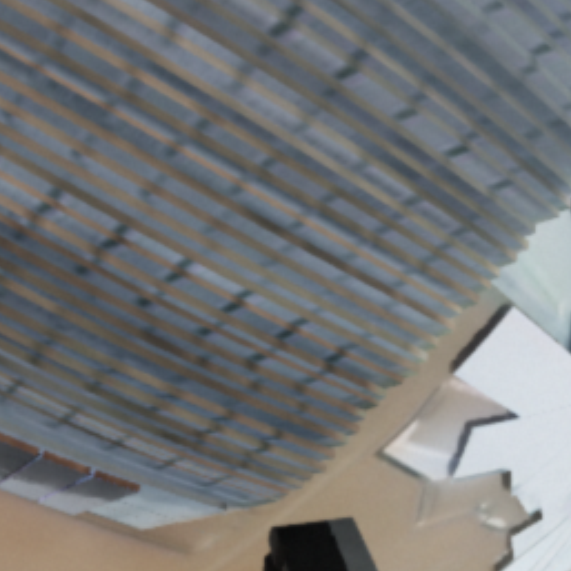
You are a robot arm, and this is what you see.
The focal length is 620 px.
I'm trying to figure out how much farther back the spot at pixel column 225, row 387 is than the spot at pixel column 243, row 167. Any idea? A rough figure will do. Write numbers in words. Two centimetres
the depth at the spot at pixel column 312, row 316? A rough figure will do. Write numbers in words. Ten centimetres
How far is the spot at pixel column 154, row 536 from where the picture was taken? A rough figure will do. Write numbers in words. Sixteen centimetres
Distance of the spot at pixel column 3, row 458 from the lens? A rough figure will do. Write numbers in words. Eleven centimetres
The spot at pixel column 445, row 192 and the spot at pixel column 74, row 47: which of them is farther from the lens? The spot at pixel column 445, row 192
Could you tell me how far apart the spot at pixel column 74, row 47 and the spot at pixel column 3, row 458 really are? A rough figure will do. Write numbers in words. Eight centimetres
